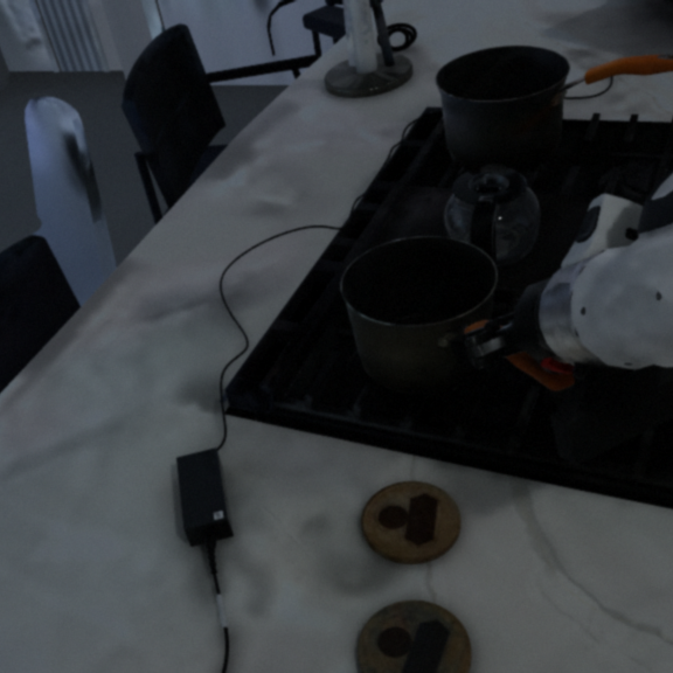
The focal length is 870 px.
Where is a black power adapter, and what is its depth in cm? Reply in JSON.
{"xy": [206, 502], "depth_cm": 92.2}
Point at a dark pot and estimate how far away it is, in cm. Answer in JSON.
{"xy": [413, 348], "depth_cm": 92.4}
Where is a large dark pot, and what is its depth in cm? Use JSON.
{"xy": [504, 88], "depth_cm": 138.6}
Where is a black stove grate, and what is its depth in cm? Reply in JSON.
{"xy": [318, 387], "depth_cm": 102.6}
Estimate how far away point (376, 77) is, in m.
1.712
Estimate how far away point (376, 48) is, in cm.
187.8
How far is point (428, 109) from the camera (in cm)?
153.4
